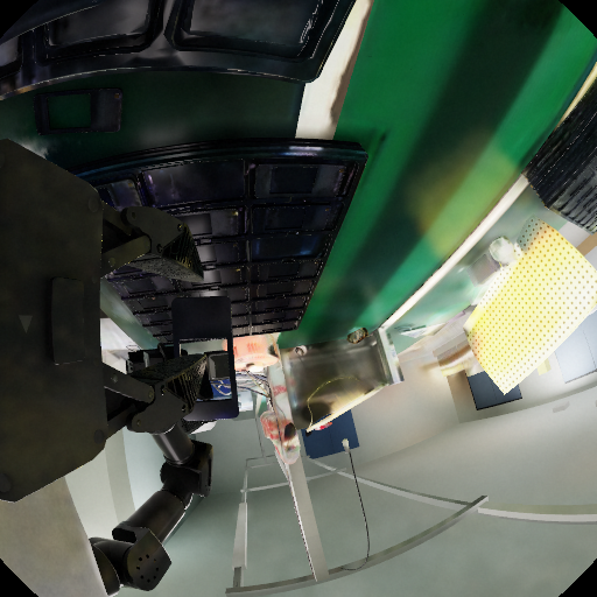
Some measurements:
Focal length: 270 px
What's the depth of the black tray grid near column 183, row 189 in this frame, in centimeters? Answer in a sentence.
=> Looking through the camera, the black tray grid near column 183, row 189 is about 28cm away.
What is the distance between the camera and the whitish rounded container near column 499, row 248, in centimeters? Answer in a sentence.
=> The whitish rounded container near column 499, row 248 has a depth from the camera of 58cm.
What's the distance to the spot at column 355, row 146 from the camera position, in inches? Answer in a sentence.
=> The estimated depth of the spot at column 355, row 146 from the camera is 11in.
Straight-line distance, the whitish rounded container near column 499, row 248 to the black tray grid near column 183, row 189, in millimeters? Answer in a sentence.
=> A straight line from the whitish rounded container near column 499, row 248 to the black tray grid near column 183, row 189 would be 727mm long.
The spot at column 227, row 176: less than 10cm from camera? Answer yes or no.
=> no
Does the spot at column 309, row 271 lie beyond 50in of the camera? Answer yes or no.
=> no
